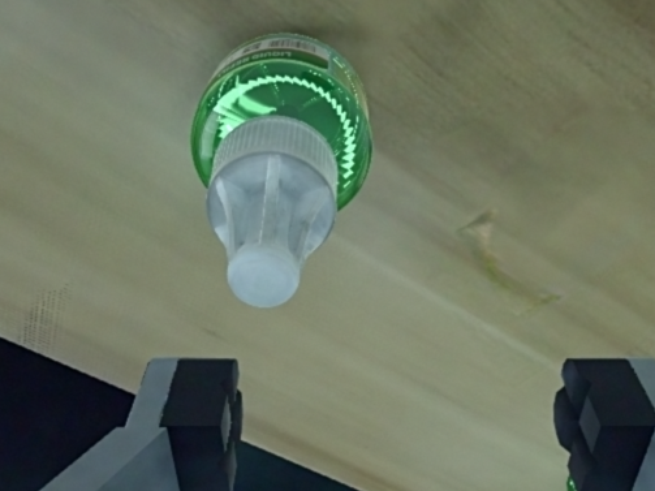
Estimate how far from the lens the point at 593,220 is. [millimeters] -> 206
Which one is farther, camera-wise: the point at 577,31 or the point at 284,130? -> point at 577,31
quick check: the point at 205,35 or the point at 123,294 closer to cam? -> point at 205,35
